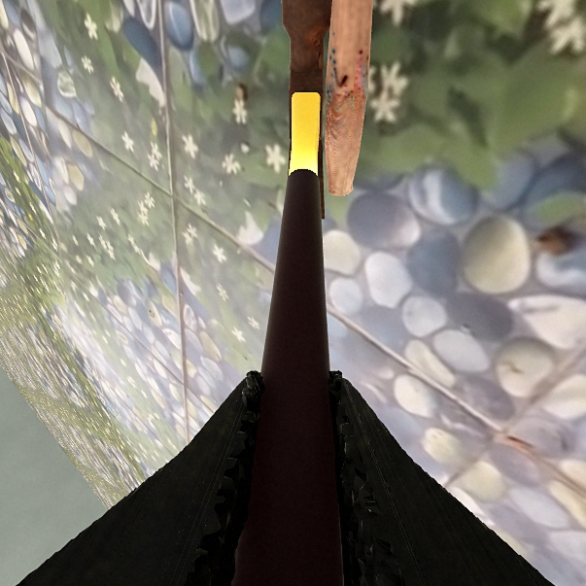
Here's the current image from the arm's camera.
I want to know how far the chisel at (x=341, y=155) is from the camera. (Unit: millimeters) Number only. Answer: 281
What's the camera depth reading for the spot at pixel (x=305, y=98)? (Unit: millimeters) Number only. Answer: 242
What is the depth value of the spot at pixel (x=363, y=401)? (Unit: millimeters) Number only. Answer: 81
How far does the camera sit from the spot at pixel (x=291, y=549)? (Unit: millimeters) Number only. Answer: 62
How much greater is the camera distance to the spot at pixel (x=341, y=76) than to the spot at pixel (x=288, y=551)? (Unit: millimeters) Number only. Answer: 189
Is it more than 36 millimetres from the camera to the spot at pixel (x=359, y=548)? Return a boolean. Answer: True
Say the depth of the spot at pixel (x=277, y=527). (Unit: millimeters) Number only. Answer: 65
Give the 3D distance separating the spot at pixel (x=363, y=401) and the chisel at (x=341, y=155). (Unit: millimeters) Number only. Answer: 228
